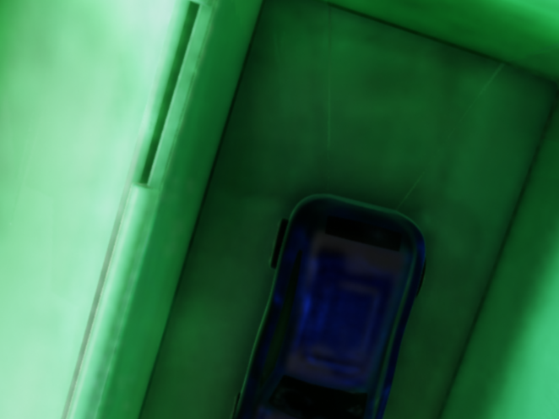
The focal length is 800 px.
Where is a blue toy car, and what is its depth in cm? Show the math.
Location: (339, 399)
Edges: (258, 331), (396, 366)
Apparent size = sqrt((396 - 258)**2 + (366 - 331)**2) = 142 px
True size ~ 3.0 cm
Distance from the camera = focal length * true size / apparent size = 800 * 3.0 / 142 = 16.9 cm
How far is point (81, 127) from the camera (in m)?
0.149
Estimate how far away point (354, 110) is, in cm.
17.2
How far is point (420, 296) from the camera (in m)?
0.181
